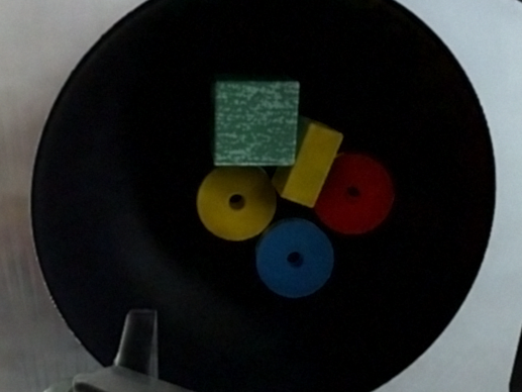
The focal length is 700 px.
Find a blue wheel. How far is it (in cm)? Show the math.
Location: (274, 253)
Edges: (275, 221), (311, 292)
Span in pixels = sqrt((311 - 275)^2 + (292 - 221)^2) = 80 px
Physical span ≈ 3.6 cm
Depth = focal length * physical span / span in pixels = 700 * 3.6 / 80 = 31.5 cm
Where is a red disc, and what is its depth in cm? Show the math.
Location: (360, 215)
Edges: (341, 232), (374, 154)
Span in pixels = sqrt((374 - 341)^2 + (232 - 154)^2) = 85 px
Physical span ≈ 3.6 cm
Depth = focal length * physical span / span in pixels = 700 * 3.6 / 85 = 29.6 cm
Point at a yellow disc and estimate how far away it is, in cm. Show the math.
Location: (210, 207)
Edges: (195, 200), (276, 203)
Span in pixels = sqrt((276 - 195)^2 + (203 - 200)^2) = 81 px
Physical span ≈ 3.5 cm
Depth = focal length * physical span / span in pixels = 700 * 3.5 / 81 = 30.2 cm
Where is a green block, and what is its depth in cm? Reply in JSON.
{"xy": [264, 106], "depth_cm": 27.1}
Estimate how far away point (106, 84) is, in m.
0.271
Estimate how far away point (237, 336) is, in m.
0.324
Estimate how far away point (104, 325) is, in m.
0.290
